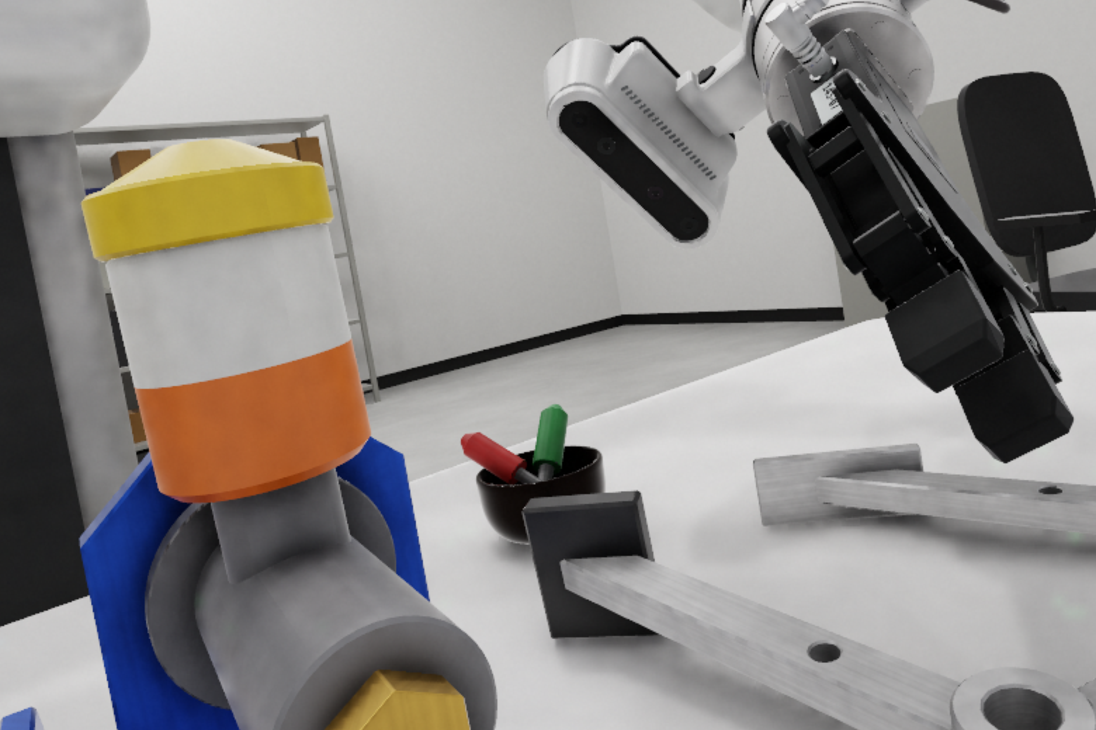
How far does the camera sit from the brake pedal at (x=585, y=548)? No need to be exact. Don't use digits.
nine inches
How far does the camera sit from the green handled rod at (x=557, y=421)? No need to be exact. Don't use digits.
fourteen inches
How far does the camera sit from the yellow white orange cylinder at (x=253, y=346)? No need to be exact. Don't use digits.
four inches
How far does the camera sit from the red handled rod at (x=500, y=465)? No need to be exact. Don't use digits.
thirteen inches
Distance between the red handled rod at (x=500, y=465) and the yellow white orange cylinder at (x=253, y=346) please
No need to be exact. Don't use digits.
ten inches
